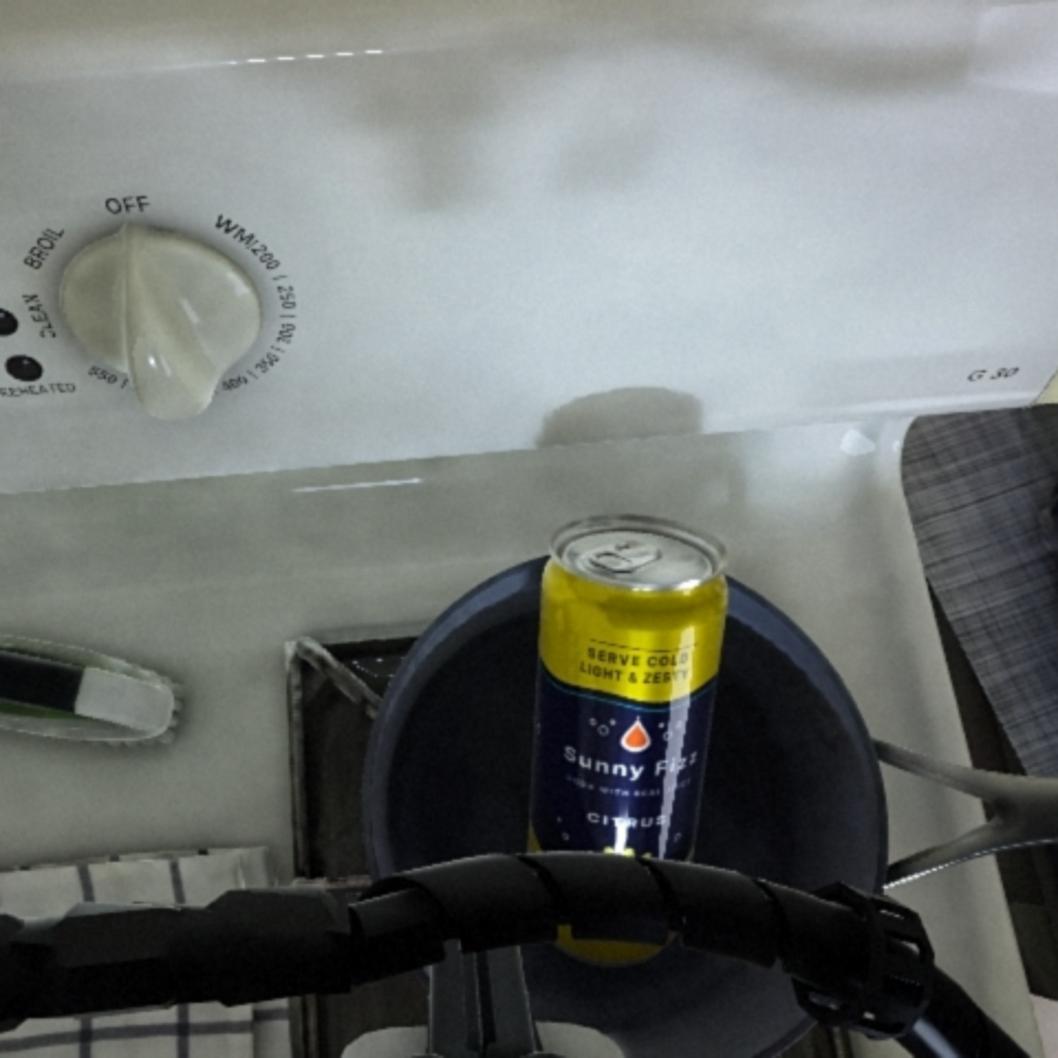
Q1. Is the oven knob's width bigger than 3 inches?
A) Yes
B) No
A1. B)

